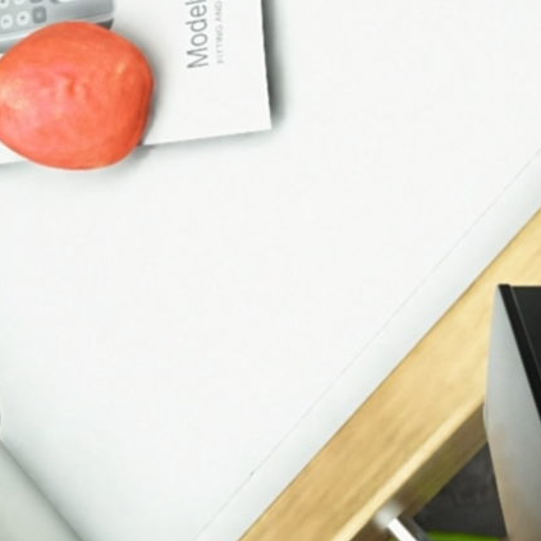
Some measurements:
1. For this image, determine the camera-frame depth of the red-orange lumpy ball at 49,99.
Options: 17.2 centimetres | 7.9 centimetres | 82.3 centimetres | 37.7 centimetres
37.7 centimetres
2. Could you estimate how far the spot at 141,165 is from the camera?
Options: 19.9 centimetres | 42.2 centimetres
42.2 centimetres
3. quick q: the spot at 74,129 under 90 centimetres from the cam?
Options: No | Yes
Yes
